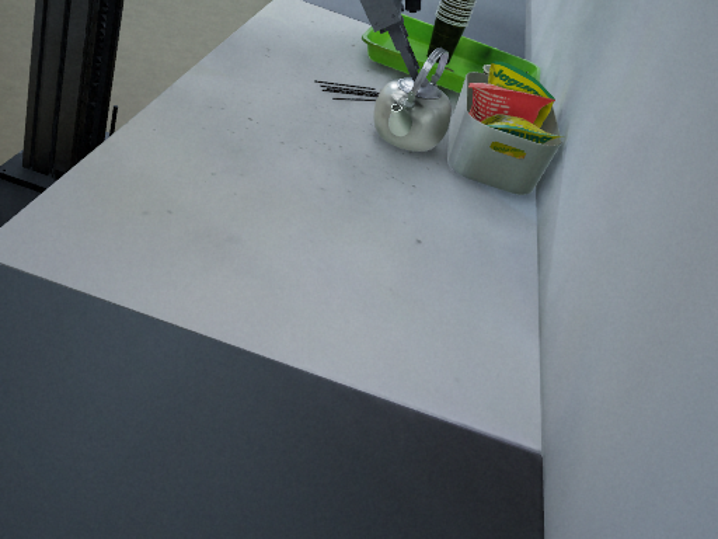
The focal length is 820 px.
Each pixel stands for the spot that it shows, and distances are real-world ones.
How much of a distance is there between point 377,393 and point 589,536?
0.854ft

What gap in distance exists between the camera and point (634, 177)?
2.782 ft

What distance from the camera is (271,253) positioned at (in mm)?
975

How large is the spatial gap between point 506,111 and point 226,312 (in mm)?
688

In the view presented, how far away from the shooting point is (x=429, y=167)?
4.295 feet

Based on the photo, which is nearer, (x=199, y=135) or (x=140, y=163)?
(x=140, y=163)

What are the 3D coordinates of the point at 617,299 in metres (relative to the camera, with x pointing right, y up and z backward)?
(0.241, -0.028, -0.765)

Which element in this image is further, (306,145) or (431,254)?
(306,145)

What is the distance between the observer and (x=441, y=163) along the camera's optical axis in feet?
4.382

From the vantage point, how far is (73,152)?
1.619 m

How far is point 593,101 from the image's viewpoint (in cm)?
117.0

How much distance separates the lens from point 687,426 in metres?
0.538

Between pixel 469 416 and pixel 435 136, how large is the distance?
607 millimetres

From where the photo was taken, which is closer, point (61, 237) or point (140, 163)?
point (61, 237)

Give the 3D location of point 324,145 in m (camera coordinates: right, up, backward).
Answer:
(-0.053, 0.190, -1.263)

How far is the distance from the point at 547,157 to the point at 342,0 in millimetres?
878

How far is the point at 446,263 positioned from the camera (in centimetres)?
107.7
